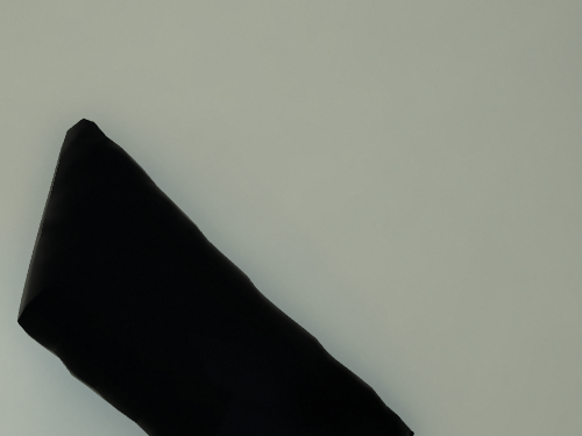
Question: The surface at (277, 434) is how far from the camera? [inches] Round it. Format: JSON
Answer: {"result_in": 24}

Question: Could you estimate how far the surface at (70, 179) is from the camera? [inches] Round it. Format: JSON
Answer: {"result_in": 25}

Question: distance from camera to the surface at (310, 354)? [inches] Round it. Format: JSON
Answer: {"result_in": 25}

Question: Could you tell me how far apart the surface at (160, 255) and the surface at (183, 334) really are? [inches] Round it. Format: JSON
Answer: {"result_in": 1}

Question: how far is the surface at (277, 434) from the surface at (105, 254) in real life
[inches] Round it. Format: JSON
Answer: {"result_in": 3}

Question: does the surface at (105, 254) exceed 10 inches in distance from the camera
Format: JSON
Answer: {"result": true}

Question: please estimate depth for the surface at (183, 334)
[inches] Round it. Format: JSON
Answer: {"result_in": 24}

